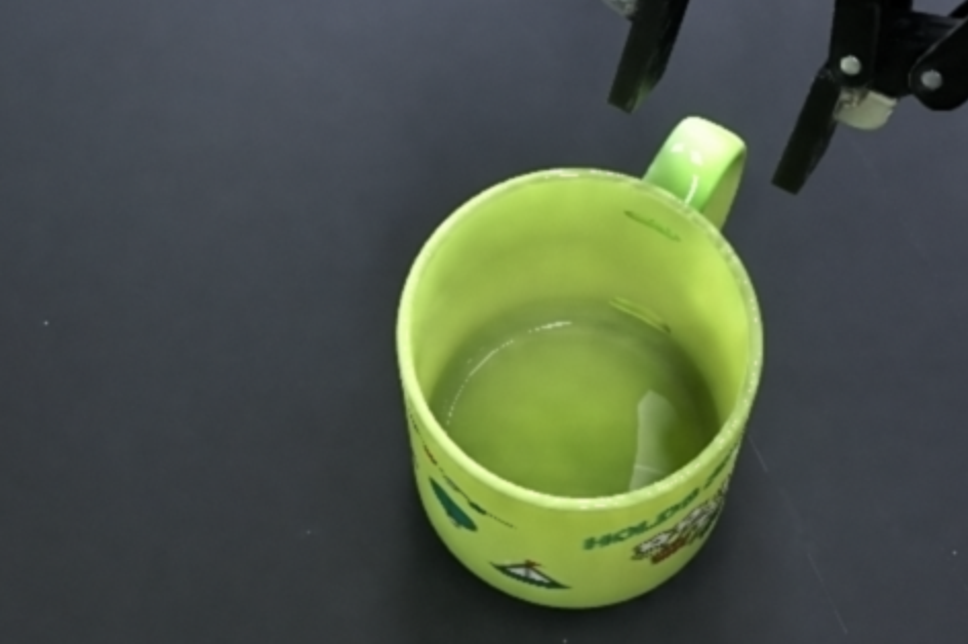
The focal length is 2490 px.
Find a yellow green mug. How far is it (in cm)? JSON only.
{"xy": [593, 308], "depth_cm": 67.8}
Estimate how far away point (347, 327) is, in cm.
69.6
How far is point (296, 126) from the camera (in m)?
0.725
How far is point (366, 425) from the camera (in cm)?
68.3
